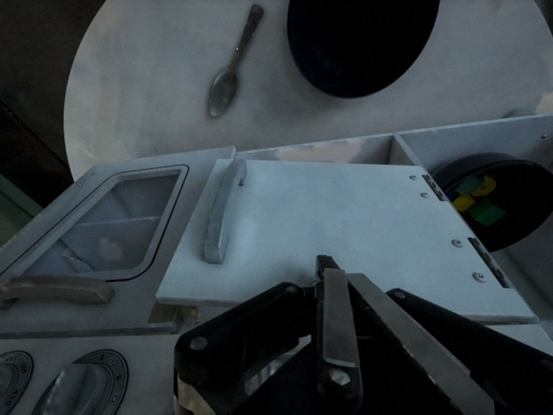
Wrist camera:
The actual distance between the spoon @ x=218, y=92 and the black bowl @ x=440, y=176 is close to 36.6 centimeters.
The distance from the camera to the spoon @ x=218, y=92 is 42.0 centimeters.
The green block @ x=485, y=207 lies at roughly 40.1 centimeters from the camera.
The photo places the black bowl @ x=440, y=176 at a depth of 37.1 centimeters.
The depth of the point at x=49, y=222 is 32.5 centimeters.
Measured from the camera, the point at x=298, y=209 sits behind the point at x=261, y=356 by 13.4 centimeters.
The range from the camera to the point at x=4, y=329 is 21.1 centimeters.
